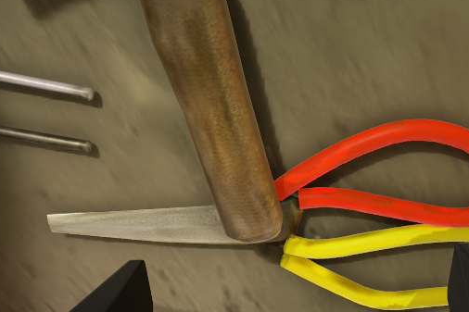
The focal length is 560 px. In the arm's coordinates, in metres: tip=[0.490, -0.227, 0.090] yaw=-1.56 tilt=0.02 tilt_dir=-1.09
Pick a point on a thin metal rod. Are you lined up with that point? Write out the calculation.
Thin metal rod: pixel (74, 91)
Where the gripper would land: (282, 54)
Gap right in the picture ~ -0.080 m
Gap up in the picture ~ -0.010 m
Picture right, in the arm's axes = (cos(yaw), sin(yaw)) = (cos(-1.56), sin(-1.56)) = (0.011, -1.000)
Picture up, in the arm's axes = (-sin(yaw), cos(yaw)) = (1.000, 0.011)
Move = gap right * picture right + gap up * picture up = -0.080 * (0.011, -1.000) + (-0.010) * (1.000, 0.011) = (-0.011, 0.080) m
Goal = tip + move = (0.490, -0.227) + (-0.011, 0.080) = (0.479, -0.147) m
Length of the move = sqrt((-0.011)**2 + 0.080**2) = 0.081 m
Lined up (within 0.02 m)? 0.081 >= 0.02, so no
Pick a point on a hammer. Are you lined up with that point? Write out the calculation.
Hammer: pixel (199, 74)
Where the gripper would land: (282, 54)
Gap right in the picture ~ -0.028 m
Gap up in the picture ~ 0.005 m, after correcting for the viewing angle (in raw pixels, the point is below the landing spot)
Picture right, in the arm's axes = (cos(yaw), sin(yaw)) = (cos(-1.56), sin(-1.56)) = (0.011, -1.000)
Picture up, in the arm's axes = (-sin(yaw), cos(yaw)) = (1.000, 0.011)
Move = gap right * picture right + gap up * picture up = -0.028 * (0.011, -1.000) + 0.005 * (1.000, 0.011) = (0.005, 0.028) m
Goal = tip + move = (0.490, -0.227) + (0.005, 0.028) = (0.495, -0.199) m
Length of the move = sqrt(0.005**2 + 0.028**2) = 0.028 m
Lined up (within 0.02 m)? 0.028 >= 0.02, so no
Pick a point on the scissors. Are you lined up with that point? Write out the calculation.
Scissors: pixel (189, 227)
Where the gripper would land: (282, 54)
Gap right in the picture ~ -0.043 m
Gap up in the picture ~ -0.078 m
Picture right, in the arm's axes = (cos(yaw), sin(yaw)) = (cos(-1.56), sin(-1.56)) = (0.011, -1.000)
Picture up, in the arm's axes = (-sin(yaw), cos(yaw)) = (1.000, 0.011)
Move = gap right * picture right + gap up * picture up = -0.043 * (0.011, -1.000) + (-0.078) * (1.000, 0.011) = (-0.078, 0.042) m
Goal = tip + move = (0.490, -0.227) + (-0.078, 0.042) = (0.412, -0.185) m
Length of the move = sqrt((-0.078)**2 + 0.042**2) = 0.089 m
Lined up (within 0.02 m)? 0.089 >= 0.02, so no
